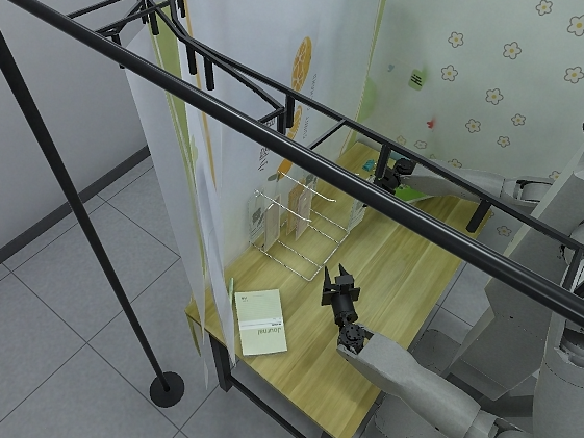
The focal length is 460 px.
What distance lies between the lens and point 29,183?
2243 mm

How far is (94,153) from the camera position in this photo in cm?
248.8

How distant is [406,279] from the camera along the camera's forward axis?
61.13 inches

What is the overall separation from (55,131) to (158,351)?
1.17m

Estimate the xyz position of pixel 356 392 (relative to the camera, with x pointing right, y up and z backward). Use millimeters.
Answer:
(180, -488, -1318)

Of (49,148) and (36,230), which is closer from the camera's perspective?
(49,148)

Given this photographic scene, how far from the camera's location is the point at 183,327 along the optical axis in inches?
86.10

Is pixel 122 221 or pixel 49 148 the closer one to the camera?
pixel 49 148

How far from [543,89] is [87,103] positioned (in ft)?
6.53

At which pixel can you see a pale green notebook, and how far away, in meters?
[252, 315], 1.425 meters

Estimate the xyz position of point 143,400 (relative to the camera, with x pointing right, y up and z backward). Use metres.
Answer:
(-0.638, -0.775, -1.977)

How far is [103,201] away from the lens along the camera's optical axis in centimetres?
261.9

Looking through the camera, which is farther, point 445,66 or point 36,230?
point 36,230

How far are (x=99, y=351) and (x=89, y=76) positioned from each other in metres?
1.30

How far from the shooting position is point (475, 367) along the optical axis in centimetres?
137.1

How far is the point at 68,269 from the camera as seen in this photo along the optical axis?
2.34 metres

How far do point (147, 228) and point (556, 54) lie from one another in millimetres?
2019

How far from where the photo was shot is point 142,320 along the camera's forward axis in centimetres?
219.4
